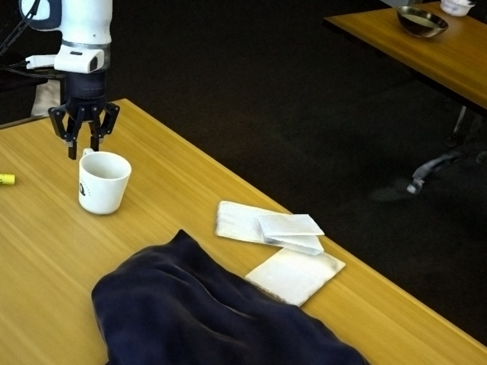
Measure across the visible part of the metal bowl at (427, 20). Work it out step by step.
Actual size ≈ 18.2 cm
Opposite edges: (396, 15), (444, 31)
Size in the image = √((444 − 396)² + (31 − 15)²) = 51 px
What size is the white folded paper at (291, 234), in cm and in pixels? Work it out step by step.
Actual size ≈ 11.2 cm
Opposite edges: (262, 234), (320, 234)
Size in the image = 320 − 262 = 58 px
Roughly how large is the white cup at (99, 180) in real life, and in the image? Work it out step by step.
Actual size ≈ 12.0 cm
Opposite edges: (89, 211), (110, 152)
Size in the image = √((110 − 89)² + (211 − 152)²) = 63 px
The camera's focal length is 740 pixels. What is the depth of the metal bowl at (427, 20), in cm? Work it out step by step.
Depth = focal length × actual size / size in the image = 740 × 18.2 / 51 = 264.1 cm
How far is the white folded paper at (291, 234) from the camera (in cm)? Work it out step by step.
Depth = focal length × actual size / size in the image = 740 × 11.2 / 58 = 142.9 cm
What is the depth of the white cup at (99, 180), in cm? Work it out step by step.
Depth = focal length × actual size / size in the image = 740 × 12.0 / 63 = 141.0 cm
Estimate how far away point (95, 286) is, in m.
1.19
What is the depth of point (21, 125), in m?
1.59
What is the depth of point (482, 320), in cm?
266.5
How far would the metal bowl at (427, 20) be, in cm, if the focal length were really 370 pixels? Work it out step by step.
Depth = focal length × actual size / size in the image = 370 × 18.2 / 51 = 132.0 cm
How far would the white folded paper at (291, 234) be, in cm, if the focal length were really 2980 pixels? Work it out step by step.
Depth = focal length × actual size / size in the image = 2980 × 11.2 / 58 = 575.4 cm
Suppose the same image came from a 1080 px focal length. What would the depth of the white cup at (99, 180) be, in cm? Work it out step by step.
Depth = focal length × actual size / size in the image = 1080 × 12.0 / 63 = 205.7 cm
